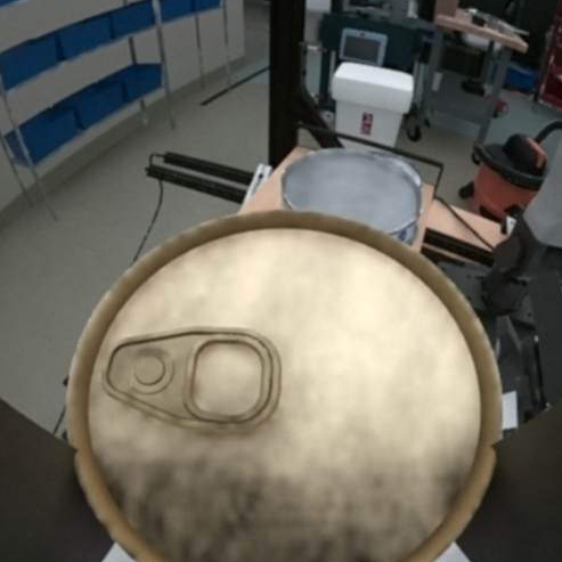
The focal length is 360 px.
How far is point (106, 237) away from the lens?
1.756 m

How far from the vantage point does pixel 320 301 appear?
7.6 centimetres

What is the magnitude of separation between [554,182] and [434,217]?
0.320 m

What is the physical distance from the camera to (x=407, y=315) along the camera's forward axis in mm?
74

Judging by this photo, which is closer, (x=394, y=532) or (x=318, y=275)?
(x=394, y=532)

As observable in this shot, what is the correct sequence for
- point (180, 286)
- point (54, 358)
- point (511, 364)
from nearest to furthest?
point (180, 286), point (511, 364), point (54, 358)

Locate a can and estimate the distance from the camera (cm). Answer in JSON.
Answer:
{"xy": [106, 508], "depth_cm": 4.8}

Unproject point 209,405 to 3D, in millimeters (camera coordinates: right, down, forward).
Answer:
(-13, 23, 63)

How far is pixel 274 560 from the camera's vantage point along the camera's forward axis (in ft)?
0.153

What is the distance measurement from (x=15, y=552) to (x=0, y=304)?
1972 millimetres

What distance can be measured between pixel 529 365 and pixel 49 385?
1.531 meters

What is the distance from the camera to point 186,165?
0.693 m

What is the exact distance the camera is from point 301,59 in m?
0.386

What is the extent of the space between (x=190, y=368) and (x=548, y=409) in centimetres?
6.1

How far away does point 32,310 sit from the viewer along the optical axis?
56.66 inches

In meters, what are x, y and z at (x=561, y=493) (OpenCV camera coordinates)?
(0.040, 0.031, 0.035)

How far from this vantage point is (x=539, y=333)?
0.188 metres

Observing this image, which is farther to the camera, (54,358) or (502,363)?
(54,358)
